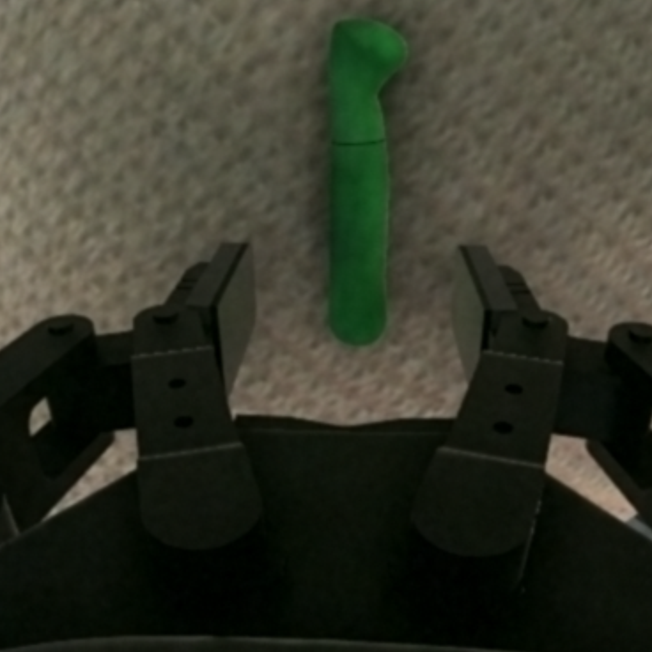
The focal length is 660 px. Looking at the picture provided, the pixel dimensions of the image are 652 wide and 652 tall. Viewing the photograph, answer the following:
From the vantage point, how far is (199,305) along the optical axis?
4.80 inches

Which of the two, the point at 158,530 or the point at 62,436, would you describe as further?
the point at 62,436

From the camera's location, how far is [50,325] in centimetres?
10.9

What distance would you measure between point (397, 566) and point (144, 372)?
4.4 cm

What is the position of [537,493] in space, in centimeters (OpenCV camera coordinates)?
(2.1, 1.7, 6.3)

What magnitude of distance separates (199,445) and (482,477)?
3.2cm

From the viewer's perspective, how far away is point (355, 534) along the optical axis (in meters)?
0.071

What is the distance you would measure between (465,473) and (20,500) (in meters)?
0.070

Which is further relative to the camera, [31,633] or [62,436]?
[62,436]

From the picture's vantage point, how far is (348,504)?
7.5cm

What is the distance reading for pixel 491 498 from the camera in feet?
0.207

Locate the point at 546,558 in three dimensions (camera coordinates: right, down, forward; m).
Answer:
(0.023, 0.026, 0.066)

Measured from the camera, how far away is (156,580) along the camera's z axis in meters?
0.063

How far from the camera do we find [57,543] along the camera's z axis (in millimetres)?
68

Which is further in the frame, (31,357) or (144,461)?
(31,357)

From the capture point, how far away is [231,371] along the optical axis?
135 mm

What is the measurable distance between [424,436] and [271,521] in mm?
25
